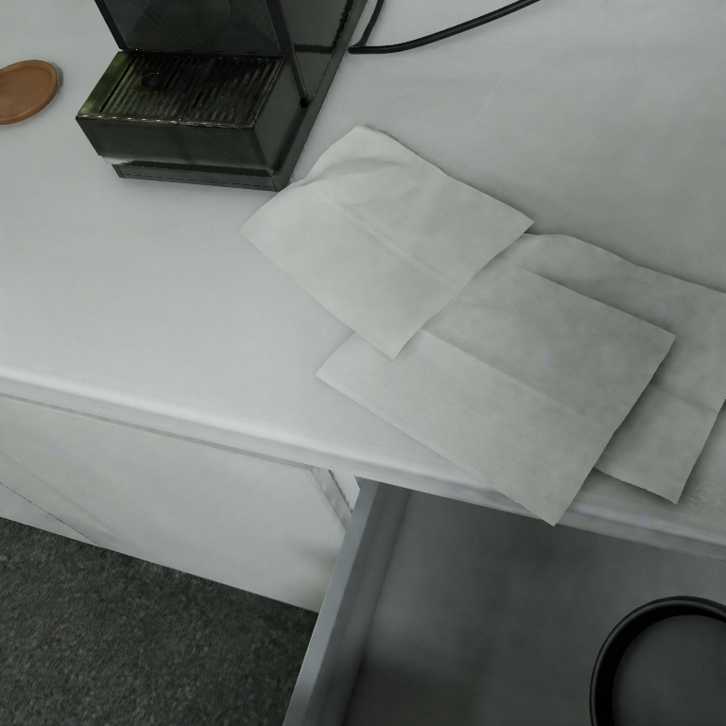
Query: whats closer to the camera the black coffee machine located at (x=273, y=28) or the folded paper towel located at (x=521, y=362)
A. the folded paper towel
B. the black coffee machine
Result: A
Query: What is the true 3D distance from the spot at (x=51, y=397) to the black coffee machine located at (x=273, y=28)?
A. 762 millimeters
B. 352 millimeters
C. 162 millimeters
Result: B
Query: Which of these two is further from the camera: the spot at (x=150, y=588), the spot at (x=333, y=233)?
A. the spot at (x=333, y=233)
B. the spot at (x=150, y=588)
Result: B
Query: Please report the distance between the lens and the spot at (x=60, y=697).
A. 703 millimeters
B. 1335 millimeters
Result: B
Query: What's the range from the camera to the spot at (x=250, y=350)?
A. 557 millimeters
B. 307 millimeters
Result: A
